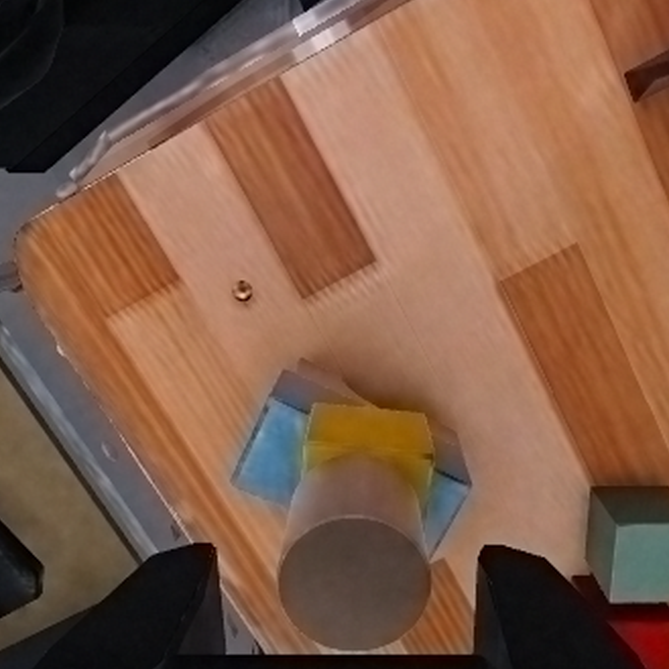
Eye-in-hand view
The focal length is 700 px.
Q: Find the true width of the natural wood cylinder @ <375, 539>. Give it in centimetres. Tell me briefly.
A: The width of the natural wood cylinder @ <375, 539> is 2.7cm.
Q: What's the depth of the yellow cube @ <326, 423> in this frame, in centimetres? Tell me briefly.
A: The estimated depth of the yellow cube @ <326, 423> from the camera is 16.6cm.
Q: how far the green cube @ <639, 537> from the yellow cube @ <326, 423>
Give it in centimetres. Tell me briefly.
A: The distance from the green cube @ <639, 537> to the yellow cube @ <326, 423> is 12.2cm.
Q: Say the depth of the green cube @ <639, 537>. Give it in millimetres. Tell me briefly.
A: Relative to the camera, the green cube @ <639, 537> sits at a depth of 226mm.
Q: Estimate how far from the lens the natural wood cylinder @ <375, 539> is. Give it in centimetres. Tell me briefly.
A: In this image, the depth of the natural wood cylinder @ <375, 539> is roughly 12.7cm.
